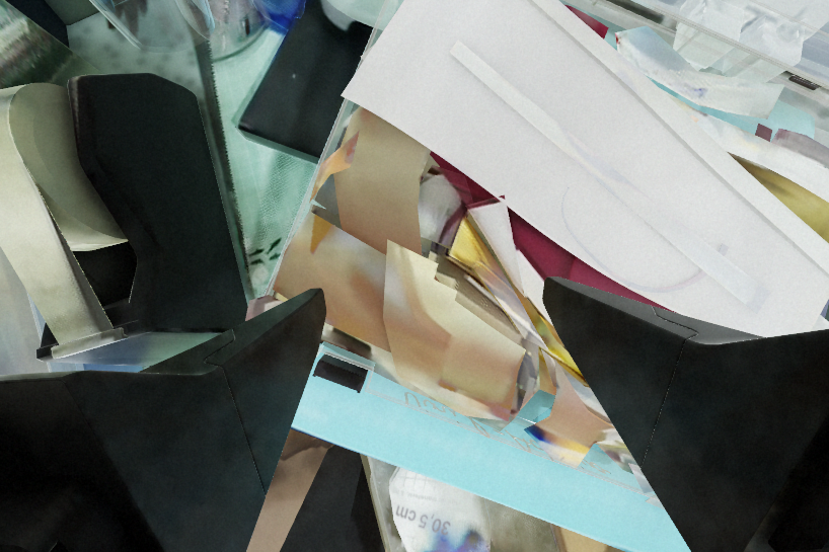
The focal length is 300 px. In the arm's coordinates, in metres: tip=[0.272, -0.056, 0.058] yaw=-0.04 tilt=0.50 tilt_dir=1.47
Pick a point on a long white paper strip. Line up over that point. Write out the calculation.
Long white paper strip: at (772, 209)
Going straight down, the gripper lands at: (423, 296)
Error right in the image ~ 0.201 m
Error up in the image ~ 0.039 m
Image right, in the arm's axes = (cos(yaw), sin(yaw)) = (cos(-0.04), sin(-0.04)) = (0.999, -0.040)
Image up, in the arm's axes = (-sin(yaw), cos(yaw)) = (0.040, 0.999)
Move = error right * image right + error up * image up = 0.201 * (0.999, -0.040) + 0.039 * (0.040, 0.999) = (0.202, 0.031) m
New position = tip + move = (0.272, -0.056) + (0.202, 0.031) = (0.474, -0.025) m
Distance to move = sqrt(0.202**2 + 0.031**2) = 0.204 m
Lined up to begin with (within 0.02 m)? 0.204 >= 0.02, so no
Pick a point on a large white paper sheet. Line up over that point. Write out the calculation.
Large white paper sheet: at (426, 82)
Going straight down, the gripper lands at: (423, 296)
Error right in the image ~ 0.006 m
Error up in the image ~ 0.115 m
Image right, in the arm's axes = (cos(yaw), sin(yaw)) = (cos(-0.04), sin(-0.04)) = (0.999, -0.040)
Image up, in the arm's axes = (-sin(yaw), cos(yaw)) = (0.040, 0.999)
Move = error right * image right + error up * image up = 0.006 * (0.999, -0.040) + 0.115 * (0.040, 0.999) = (0.011, 0.115) m
New position = tip + move = (0.272, -0.056) + (0.011, 0.115) = (0.283, 0.059) m
Distance to move = sqrt(0.011**2 + 0.115**2) = 0.116 m
Lined up to begin with (within 0.02 m)? 0.116 >= 0.02, so no
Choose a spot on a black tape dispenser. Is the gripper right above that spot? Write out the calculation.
Black tape dispenser: at (77, 210)
Going straight down, the gripper lands at: (423, 296)
Error right in the image ~ -0.172 m
Error up in the image ~ 0.052 m
Image right, in the arm's axes = (cos(yaw), sin(yaw)) = (cos(-0.04), sin(-0.04)) = (0.999, -0.040)
Image up, in the arm's axes = (-sin(yaw), cos(yaw)) = (0.040, 0.999)
Move = error right * image right + error up * image up = -0.172 * (0.999, -0.040) + 0.052 * (0.040, 0.999) = (-0.170, 0.059) m
New position = tip + move = (0.272, -0.056) + (-0.170, 0.059) = (0.102, 0.003) m
Distance to move = sqrt((-0.170)**2 + 0.059**2) = 0.180 m
Lined up (within 0.02 m)? 0.180 >= 0.02, so no
